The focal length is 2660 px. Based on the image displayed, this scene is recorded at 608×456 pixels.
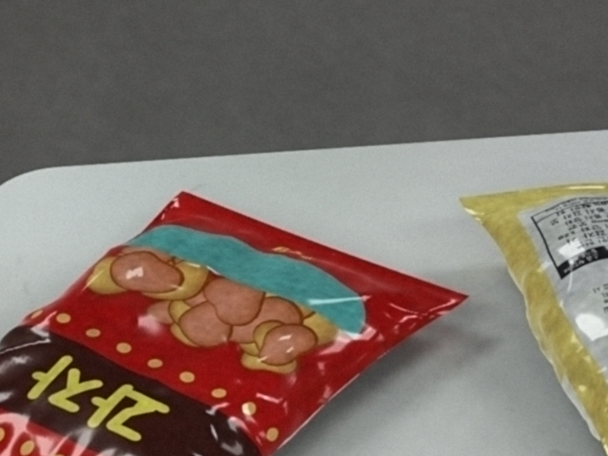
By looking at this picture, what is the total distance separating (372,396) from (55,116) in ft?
5.58

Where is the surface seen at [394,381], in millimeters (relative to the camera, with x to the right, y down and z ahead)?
(41, 70, 1216)

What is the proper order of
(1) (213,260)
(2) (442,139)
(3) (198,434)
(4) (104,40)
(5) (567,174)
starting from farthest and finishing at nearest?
(4) (104,40), (2) (442,139), (5) (567,174), (1) (213,260), (3) (198,434)

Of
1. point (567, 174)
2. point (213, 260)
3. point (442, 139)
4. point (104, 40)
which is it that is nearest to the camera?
point (213, 260)

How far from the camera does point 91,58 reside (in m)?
2.97

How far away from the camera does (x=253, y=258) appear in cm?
124.1

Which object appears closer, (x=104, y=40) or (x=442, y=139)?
(x=442, y=139)

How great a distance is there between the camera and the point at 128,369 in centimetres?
115.8

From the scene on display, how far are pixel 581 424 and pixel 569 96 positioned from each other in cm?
169.1

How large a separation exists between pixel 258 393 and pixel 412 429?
0.267 feet

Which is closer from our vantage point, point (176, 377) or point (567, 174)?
point (176, 377)

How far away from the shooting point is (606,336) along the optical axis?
1.14m

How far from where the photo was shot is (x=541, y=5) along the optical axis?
301.2 cm

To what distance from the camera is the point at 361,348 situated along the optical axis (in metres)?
1.19

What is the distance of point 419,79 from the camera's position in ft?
9.50

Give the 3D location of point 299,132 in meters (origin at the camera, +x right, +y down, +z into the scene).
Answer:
(-0.005, -0.102, 2.821)

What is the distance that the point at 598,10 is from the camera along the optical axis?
9.832 ft

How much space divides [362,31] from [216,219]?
67.59 inches

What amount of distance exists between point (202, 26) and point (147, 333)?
1852 mm

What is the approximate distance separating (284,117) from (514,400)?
1.66 m

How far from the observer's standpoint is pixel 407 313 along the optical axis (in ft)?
3.97

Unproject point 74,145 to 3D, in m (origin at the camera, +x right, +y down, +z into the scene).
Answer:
(-0.244, -0.088, 2.821)

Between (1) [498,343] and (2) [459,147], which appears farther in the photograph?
(2) [459,147]
